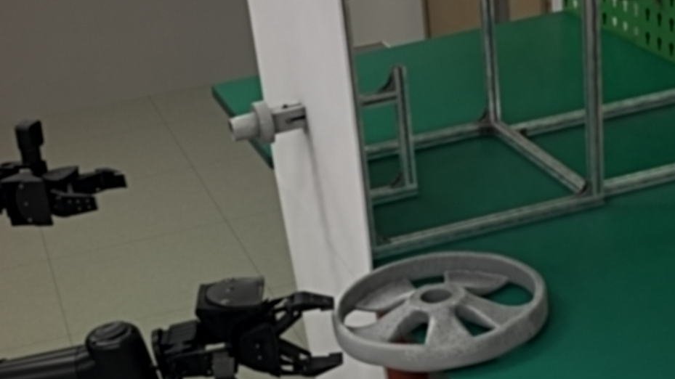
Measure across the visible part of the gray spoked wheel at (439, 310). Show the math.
Real span ≈ 28.6 cm
Endpoints: (333, 328), (546, 293)
Span in pixels = √((546 − 333)² + (328 − 293)²) = 216 px
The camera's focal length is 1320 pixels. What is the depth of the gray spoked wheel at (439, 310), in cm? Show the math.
Depth = focal length × real span / span in pixels = 1320 × 28.6 / 216 = 174.8 cm
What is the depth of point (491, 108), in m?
2.42
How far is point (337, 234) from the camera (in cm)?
207.4
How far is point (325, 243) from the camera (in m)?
2.18
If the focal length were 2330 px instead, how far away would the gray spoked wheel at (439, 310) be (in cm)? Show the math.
Depth = focal length × real span / span in pixels = 2330 × 28.6 / 216 = 308.5 cm
